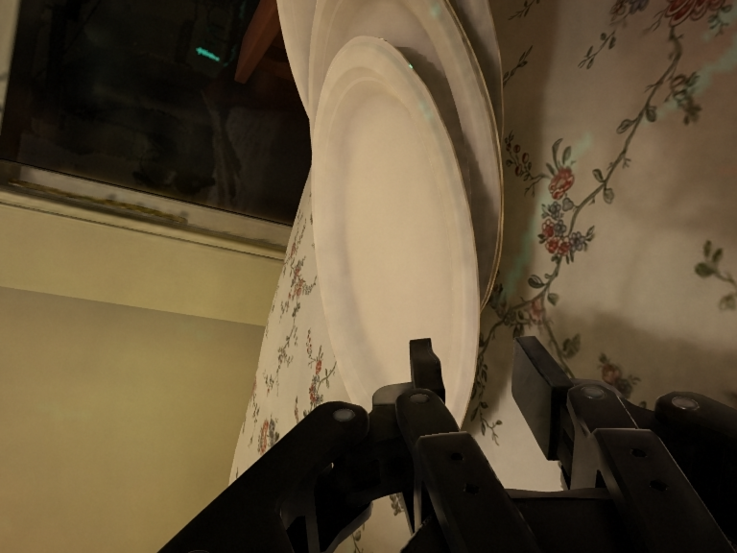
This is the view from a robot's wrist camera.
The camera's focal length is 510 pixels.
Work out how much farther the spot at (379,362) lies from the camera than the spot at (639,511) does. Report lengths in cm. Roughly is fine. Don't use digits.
Twenty-nine centimetres.
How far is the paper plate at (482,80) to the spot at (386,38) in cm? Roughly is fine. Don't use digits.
Eleven centimetres.
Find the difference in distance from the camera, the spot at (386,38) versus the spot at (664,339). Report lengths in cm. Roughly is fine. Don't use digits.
Twelve centimetres.
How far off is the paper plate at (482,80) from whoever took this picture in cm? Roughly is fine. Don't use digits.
Twenty-two centimetres.
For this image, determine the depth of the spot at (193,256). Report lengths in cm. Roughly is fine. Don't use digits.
Eighty centimetres.
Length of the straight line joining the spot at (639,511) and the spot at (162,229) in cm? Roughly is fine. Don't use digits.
Eighty centimetres.
